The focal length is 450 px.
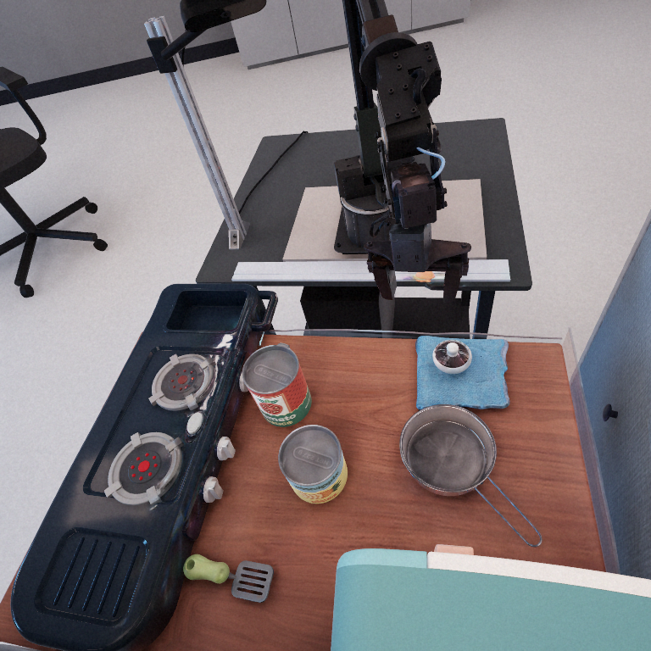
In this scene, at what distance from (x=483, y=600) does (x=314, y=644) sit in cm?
20.3

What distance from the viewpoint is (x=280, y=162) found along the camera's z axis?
954 mm

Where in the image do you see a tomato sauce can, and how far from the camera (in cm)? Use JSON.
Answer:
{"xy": [263, 376], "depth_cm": 50.6}

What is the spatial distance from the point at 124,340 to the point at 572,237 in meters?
1.726

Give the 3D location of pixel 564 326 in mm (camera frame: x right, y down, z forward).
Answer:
(759, 4, 1414)

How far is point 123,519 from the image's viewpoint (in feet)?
1.502

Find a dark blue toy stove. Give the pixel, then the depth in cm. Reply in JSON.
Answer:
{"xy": [118, 483], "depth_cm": 48.0}

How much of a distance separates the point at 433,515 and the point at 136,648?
30.4 centimetres

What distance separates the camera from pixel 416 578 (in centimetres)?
28.9

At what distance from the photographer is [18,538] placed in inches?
49.91

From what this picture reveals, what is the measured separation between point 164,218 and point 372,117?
184.5 cm

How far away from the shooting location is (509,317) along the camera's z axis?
147.2cm

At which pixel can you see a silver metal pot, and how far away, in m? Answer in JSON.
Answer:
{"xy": [441, 439], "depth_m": 0.501}

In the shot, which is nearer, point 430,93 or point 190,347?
point 430,93

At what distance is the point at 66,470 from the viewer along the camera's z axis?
4.537ft

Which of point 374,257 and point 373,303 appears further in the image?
point 373,303

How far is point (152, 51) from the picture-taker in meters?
0.562

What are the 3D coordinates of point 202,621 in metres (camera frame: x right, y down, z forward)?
(-0.118, 0.284, 0.427)

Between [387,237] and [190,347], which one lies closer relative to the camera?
[190,347]

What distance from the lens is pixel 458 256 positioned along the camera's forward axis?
42.4 centimetres
